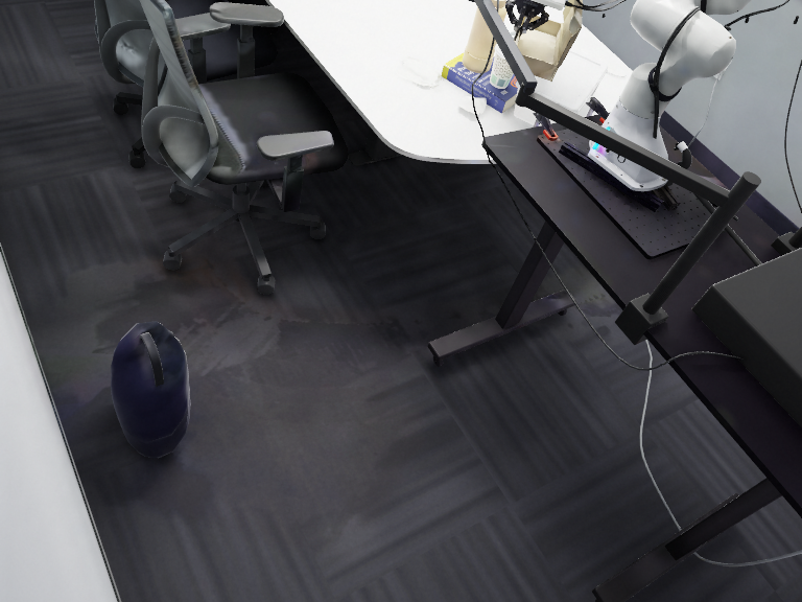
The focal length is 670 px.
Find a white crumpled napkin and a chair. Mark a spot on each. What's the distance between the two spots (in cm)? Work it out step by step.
White crumpled napkin: at (419, 72), depth ≈ 213.3 cm
Chair: at (270, 121), depth ≈ 218.8 cm
Gap across the image ≈ 50.0 cm
Depth gap = 218.8 − 213.3 = 5.5 cm
Straight-line distance = √(gap across the image² + depth gap²) = √(50.0² + 5.5²) = 50.3 cm
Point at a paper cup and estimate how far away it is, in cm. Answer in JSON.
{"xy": [504, 76], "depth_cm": 206.7}
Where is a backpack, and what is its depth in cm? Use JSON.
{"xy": [150, 426], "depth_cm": 179.3}
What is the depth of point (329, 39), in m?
2.175
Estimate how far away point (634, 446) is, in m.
2.319
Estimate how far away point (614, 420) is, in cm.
237.0
